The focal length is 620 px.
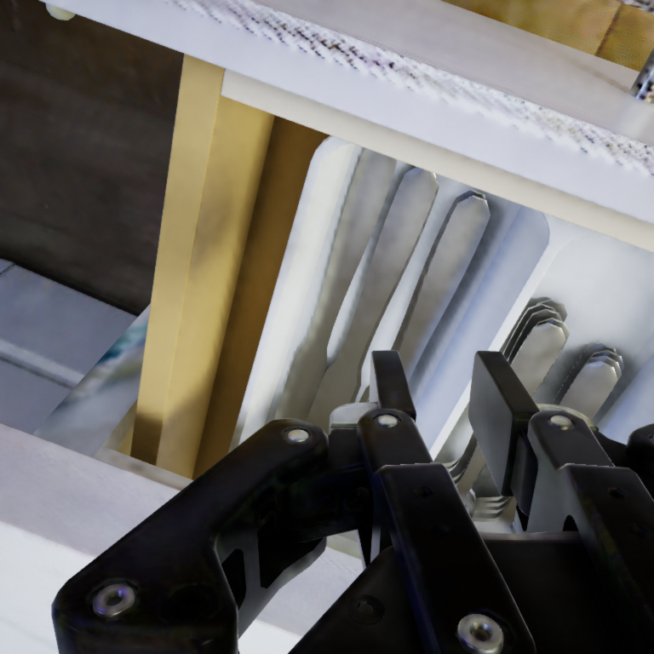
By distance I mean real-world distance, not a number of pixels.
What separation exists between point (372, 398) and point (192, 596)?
8.5 cm

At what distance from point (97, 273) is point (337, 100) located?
1238 millimetres

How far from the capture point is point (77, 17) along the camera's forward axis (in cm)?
102.8

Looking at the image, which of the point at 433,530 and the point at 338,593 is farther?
the point at 338,593

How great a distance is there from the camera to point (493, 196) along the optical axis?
28.2cm

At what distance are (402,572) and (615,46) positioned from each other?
39.03 inches

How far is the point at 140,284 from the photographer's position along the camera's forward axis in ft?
4.261

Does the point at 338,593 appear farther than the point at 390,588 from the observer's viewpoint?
Yes

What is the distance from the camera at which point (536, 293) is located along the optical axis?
30.3 cm

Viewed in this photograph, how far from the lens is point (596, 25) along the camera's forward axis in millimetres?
873

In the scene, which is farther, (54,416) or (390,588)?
(54,416)

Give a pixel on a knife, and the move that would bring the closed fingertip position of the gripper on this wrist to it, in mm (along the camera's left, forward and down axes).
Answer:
(401, 244), offset (-7, 126, -56)

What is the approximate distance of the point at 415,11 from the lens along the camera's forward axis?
23.3cm

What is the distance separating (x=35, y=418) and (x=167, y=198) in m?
0.933

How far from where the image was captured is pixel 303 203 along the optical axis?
0.824 ft

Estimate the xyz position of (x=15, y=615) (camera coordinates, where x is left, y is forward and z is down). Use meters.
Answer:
(0.122, 0.241, 0.113)

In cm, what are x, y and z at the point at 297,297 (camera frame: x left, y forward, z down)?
(1.5, 31.7, -1.5)

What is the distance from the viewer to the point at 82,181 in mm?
1196
